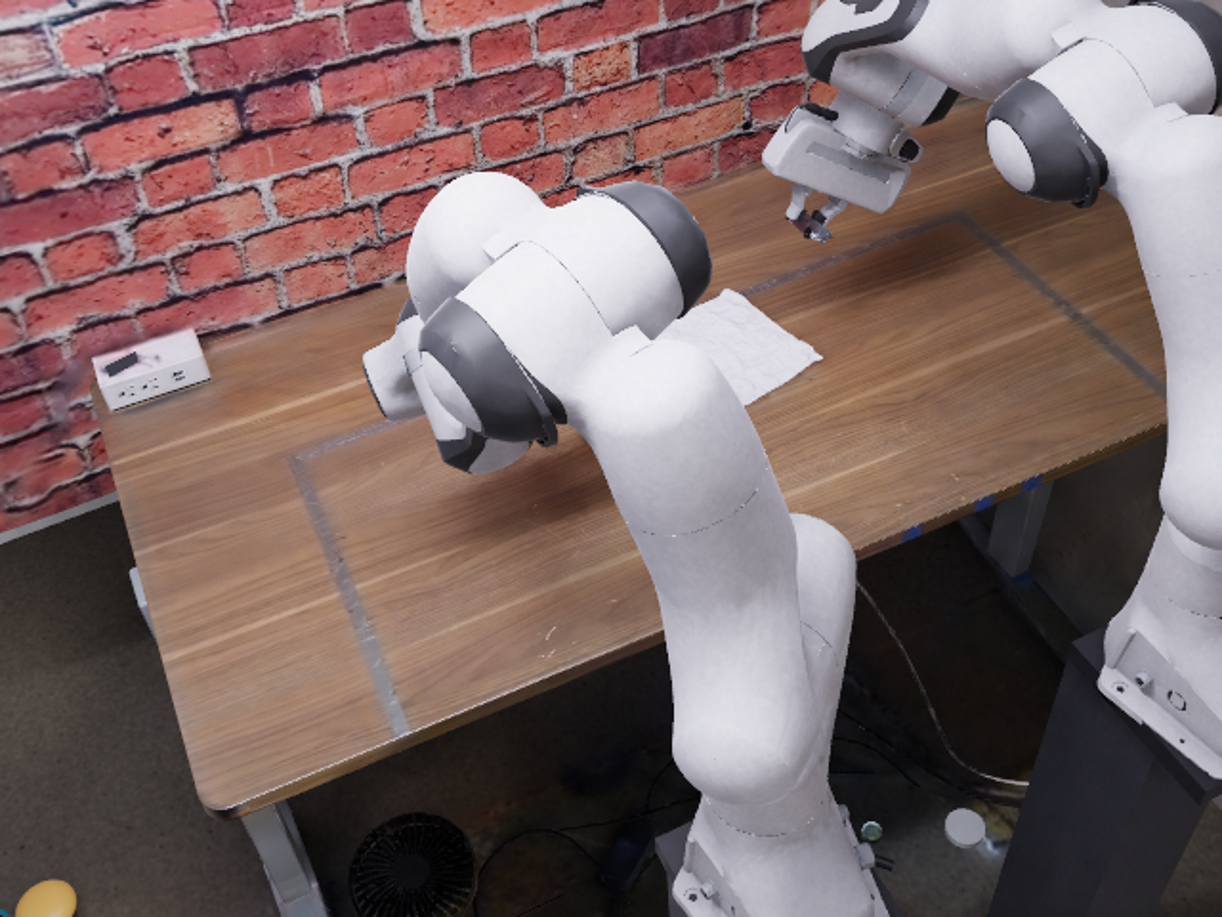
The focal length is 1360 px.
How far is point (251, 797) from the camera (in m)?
1.410
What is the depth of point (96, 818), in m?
2.388
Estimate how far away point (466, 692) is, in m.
1.485
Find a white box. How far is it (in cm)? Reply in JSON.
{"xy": [144, 362], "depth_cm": 182.8}
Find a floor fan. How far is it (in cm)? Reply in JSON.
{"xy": [407, 875], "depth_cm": 218.3}
